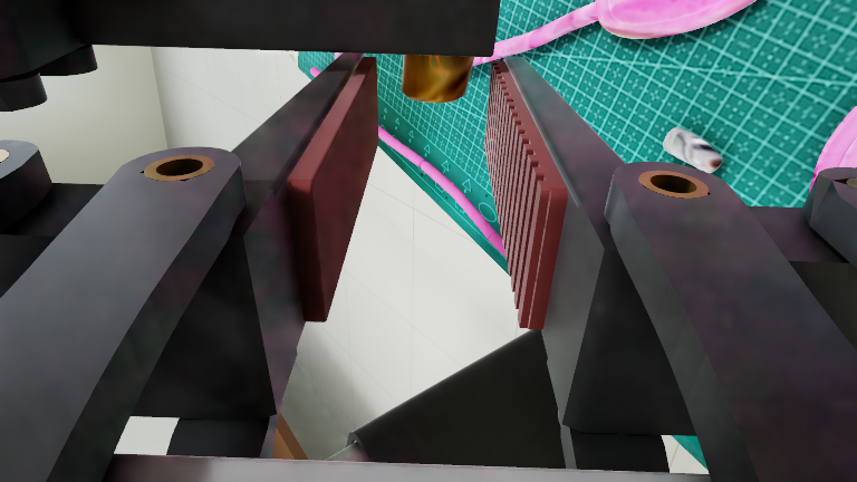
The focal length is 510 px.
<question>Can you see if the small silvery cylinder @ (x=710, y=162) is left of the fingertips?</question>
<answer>No</answer>
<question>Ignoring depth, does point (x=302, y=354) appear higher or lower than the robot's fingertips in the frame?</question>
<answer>Lower</answer>
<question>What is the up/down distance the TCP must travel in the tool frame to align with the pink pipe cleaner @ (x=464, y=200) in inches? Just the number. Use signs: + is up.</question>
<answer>-4.2</answer>
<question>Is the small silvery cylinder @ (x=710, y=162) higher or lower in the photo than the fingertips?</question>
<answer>Lower</answer>
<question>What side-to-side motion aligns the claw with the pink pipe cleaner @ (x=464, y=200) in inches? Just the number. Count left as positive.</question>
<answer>-0.7</answer>
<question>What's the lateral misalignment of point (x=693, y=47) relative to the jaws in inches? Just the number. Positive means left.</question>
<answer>-3.8</answer>
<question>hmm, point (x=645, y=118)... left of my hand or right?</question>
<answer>right</answer>
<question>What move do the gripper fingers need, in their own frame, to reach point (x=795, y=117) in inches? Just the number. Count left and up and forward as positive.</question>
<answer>-4.9, -0.7, +2.1</answer>
